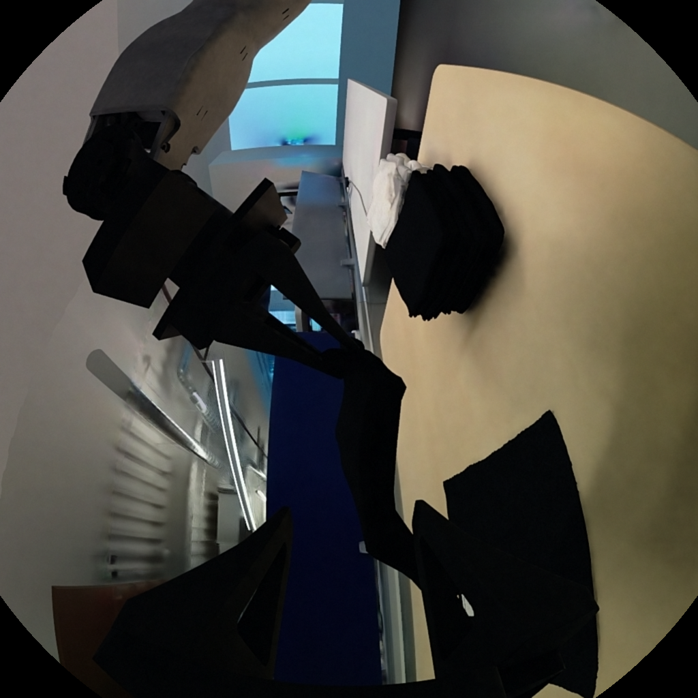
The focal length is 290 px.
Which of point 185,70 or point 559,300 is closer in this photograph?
point 185,70

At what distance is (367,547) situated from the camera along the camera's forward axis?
10.7 cm

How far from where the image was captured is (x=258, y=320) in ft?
0.482

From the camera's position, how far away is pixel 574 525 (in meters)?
0.171

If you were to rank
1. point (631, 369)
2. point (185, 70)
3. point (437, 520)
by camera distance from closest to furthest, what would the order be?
1. point (437, 520)
2. point (185, 70)
3. point (631, 369)

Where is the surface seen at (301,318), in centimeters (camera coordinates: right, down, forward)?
(-23.3, -14.9, 142.9)

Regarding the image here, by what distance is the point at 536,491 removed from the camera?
236 millimetres

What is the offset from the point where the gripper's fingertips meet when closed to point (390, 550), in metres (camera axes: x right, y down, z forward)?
(0.016, 0.021, 0.002)

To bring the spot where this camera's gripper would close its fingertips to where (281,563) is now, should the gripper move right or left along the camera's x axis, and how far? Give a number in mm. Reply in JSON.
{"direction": "left", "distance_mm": 25}

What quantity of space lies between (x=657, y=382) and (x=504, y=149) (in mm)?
300

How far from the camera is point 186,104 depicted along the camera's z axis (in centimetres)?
12.6

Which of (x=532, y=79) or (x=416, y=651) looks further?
(x=416, y=651)

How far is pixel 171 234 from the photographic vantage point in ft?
0.248

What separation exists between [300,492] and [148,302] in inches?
32.85

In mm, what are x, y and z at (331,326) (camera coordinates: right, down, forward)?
(-9, -12, 159)

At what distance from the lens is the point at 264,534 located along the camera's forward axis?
0.075m

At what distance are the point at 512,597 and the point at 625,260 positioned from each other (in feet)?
0.747

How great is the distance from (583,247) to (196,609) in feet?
0.988

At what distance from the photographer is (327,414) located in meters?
0.947

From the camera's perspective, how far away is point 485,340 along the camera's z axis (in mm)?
363

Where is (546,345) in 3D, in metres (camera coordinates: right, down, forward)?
(0.192, -0.004, 0.243)

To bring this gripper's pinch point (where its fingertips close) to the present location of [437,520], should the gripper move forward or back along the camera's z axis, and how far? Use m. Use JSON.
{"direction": "back", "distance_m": 0.024}

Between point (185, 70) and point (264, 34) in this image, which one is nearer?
point (185, 70)

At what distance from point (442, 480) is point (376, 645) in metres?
0.593

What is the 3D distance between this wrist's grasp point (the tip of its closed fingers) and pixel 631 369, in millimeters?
210

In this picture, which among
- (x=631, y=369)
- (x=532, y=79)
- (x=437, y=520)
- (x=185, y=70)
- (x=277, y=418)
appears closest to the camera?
(x=437, y=520)

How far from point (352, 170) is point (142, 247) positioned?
5.673ft
